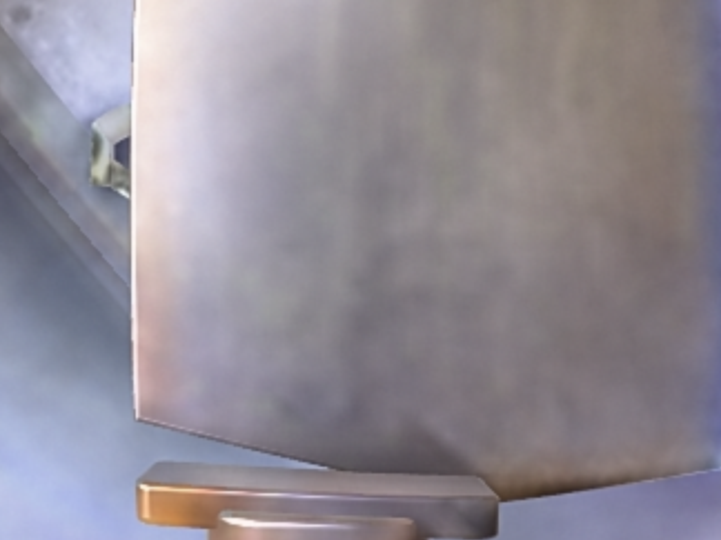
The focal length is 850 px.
The steel cleaver knife @ (374, 290) and pixel (677, 52) sit about 4.3 cm from each other.
The vector from pixel (310, 121) to pixel (613, 418) has a length of 4.4 cm.
Looking through the camera, the steel cleaver knife @ (374, 290) is about 8.6 cm away.
The distance of pixel (693, 158) from pixel (706, 454) is about 3.2 cm.
Pixel (706, 454) appears at a camera distance of 8.7 cm.
The photo places pixel (332, 203) at a depth of 8.6 cm.
Taking depth into account, pixel (332, 203) and pixel (261, 332) are 1.5 cm apart.
